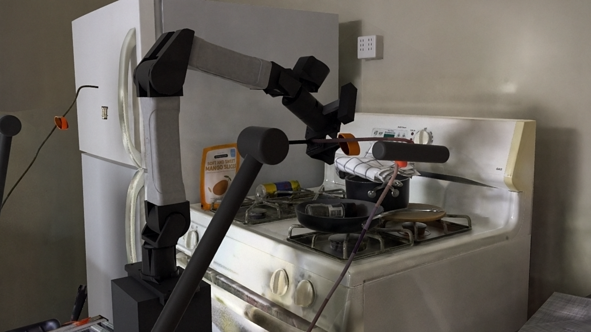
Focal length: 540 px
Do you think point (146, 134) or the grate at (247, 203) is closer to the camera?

Point (146, 134)

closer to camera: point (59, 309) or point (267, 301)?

Point (267, 301)

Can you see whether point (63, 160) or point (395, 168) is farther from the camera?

Point (63, 160)

